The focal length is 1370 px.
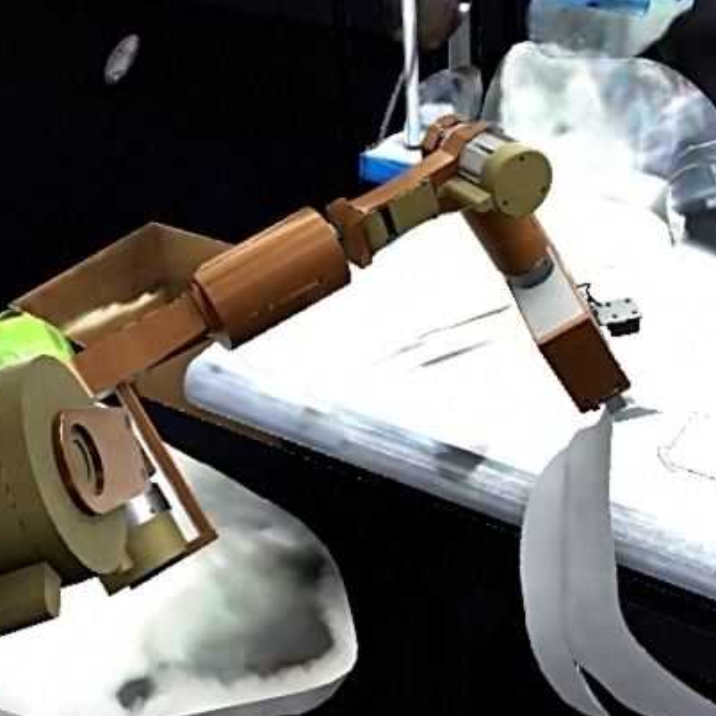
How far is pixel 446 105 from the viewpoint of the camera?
191.1 cm

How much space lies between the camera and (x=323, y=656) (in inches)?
55.76

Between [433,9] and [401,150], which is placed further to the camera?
[433,9]

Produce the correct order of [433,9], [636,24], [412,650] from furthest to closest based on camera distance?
[433,9] > [412,650] > [636,24]

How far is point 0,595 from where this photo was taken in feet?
1.331

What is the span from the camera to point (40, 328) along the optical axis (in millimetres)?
1997

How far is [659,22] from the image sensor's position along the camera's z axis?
1.779m

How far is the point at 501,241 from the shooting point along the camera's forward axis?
3.287ft

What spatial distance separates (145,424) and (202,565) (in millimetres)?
634

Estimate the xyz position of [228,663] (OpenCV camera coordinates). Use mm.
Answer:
(-132, 312, 1397)

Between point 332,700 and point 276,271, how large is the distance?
751 mm

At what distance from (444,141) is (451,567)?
0.831m

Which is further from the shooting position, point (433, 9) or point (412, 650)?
point (433, 9)

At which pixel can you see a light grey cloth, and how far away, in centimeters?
(570, 533), 124.4 centimeters

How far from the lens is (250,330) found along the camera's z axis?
879mm

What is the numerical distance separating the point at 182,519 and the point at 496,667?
2.436ft

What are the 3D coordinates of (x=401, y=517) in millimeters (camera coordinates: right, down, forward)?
(55, 201, 1728)

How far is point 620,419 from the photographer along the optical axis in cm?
119.1
